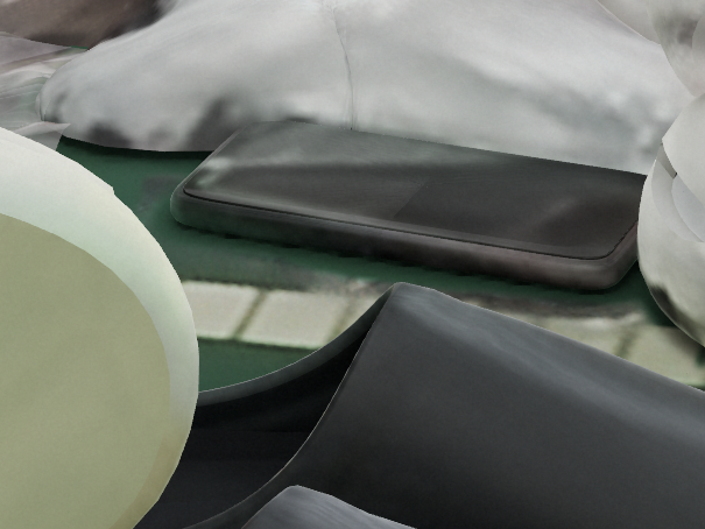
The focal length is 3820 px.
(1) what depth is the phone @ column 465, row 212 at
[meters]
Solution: 1.3 m
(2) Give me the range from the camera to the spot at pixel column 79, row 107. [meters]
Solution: 1.4 m
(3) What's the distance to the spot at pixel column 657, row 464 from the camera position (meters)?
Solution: 1.0 m
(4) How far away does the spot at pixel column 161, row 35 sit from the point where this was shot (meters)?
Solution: 1.4 m
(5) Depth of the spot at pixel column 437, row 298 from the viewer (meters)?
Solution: 1.1 m
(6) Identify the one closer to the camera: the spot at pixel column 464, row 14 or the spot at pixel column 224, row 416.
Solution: the spot at pixel column 224, row 416
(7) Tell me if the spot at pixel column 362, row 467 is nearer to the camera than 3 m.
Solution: yep
